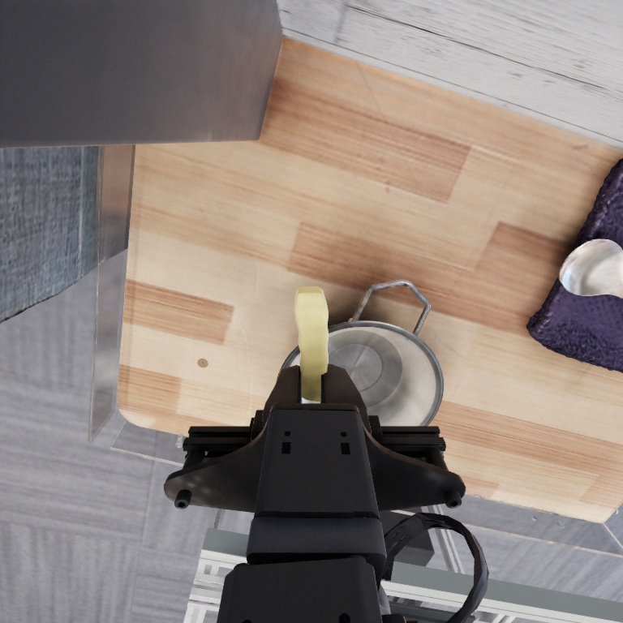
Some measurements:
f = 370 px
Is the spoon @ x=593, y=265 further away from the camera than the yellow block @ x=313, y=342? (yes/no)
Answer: yes
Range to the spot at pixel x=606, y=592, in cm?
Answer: roughly 135.6cm
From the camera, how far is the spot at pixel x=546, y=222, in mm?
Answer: roughly 204mm
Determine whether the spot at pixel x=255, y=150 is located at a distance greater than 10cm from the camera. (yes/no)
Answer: yes
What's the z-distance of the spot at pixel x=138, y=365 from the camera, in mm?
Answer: roughly 242mm
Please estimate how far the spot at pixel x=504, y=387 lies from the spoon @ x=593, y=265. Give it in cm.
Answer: roughly 9.3cm
